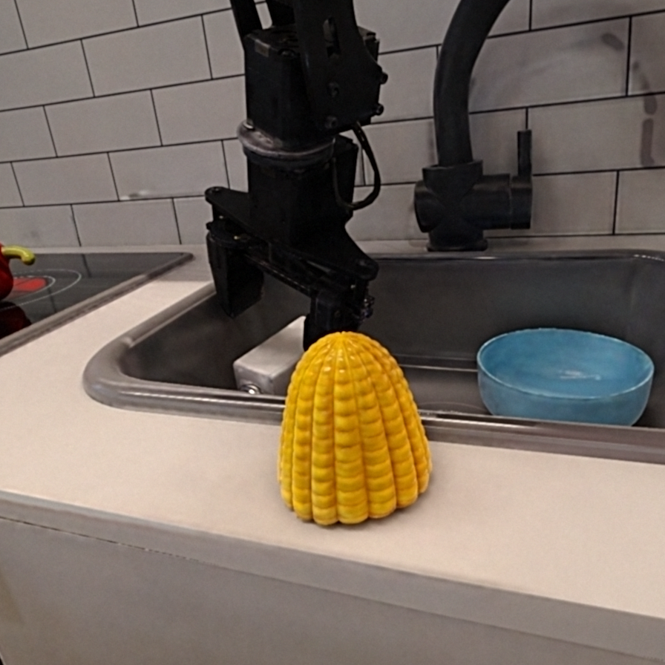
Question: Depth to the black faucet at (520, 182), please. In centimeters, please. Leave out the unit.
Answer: 31.7

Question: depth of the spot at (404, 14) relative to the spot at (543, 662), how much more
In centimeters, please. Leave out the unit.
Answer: 22.4

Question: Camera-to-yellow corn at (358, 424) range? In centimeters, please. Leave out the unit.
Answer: 12.3

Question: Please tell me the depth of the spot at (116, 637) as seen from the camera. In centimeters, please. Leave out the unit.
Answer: 16.4

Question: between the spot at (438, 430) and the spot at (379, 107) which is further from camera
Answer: spot at (379, 107)

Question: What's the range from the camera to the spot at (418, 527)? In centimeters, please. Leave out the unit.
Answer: 12.6

